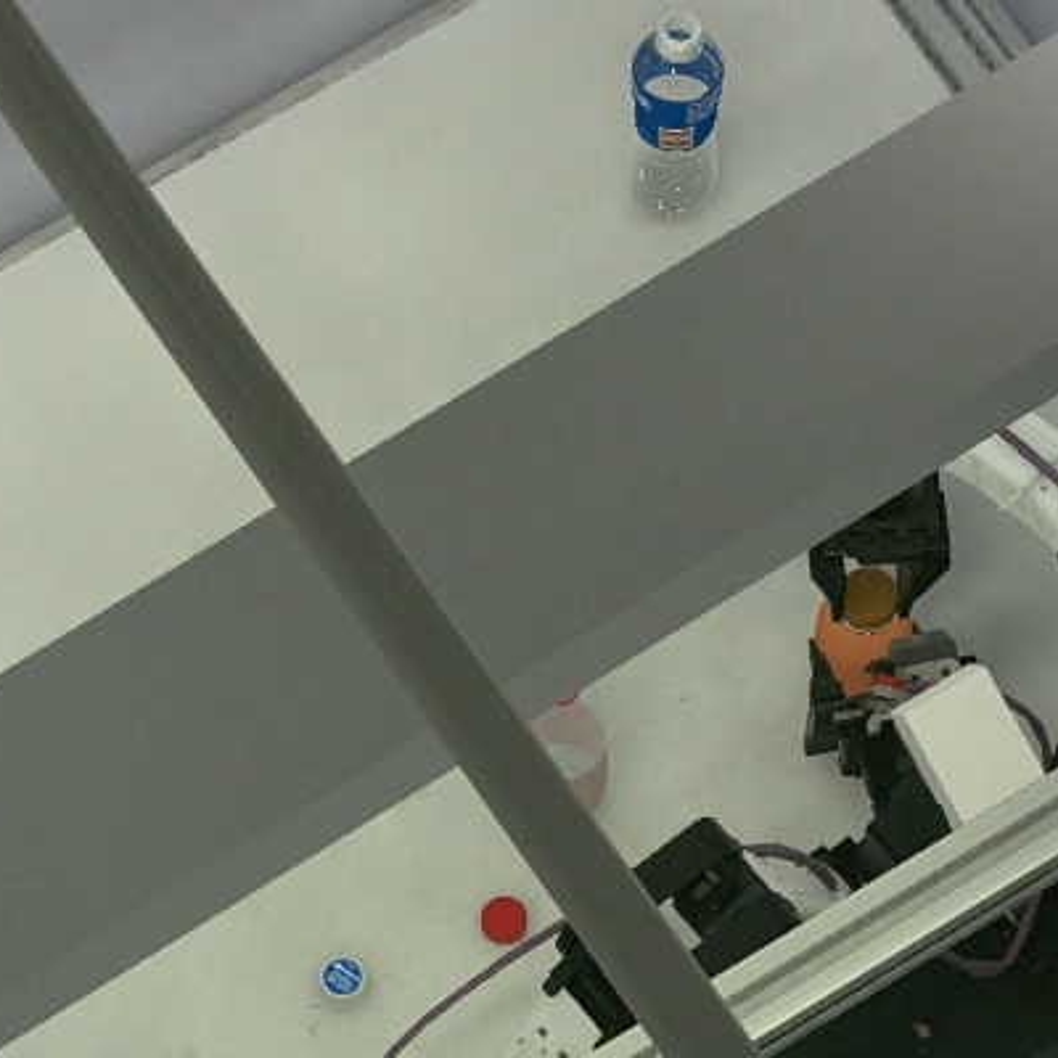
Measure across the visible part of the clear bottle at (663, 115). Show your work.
Actual size ≈ 5.5 cm
Edges: (635, 114), (716, 118)
Apparent size = √((716 − 635)² + (118 − 114)²) = 81 px
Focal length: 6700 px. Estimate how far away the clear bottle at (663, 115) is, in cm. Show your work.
Depth = focal length × actual size ÷ apparent size = 6700 × 5.5 ÷ 81 = 454.9 cm
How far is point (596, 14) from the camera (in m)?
4.730
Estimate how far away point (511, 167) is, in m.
4.682
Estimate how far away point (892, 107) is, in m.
4.688
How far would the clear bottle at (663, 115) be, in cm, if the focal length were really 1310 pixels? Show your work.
Depth = focal length × actual size ÷ apparent size = 1310 × 5.5 ÷ 81 = 89.0 cm
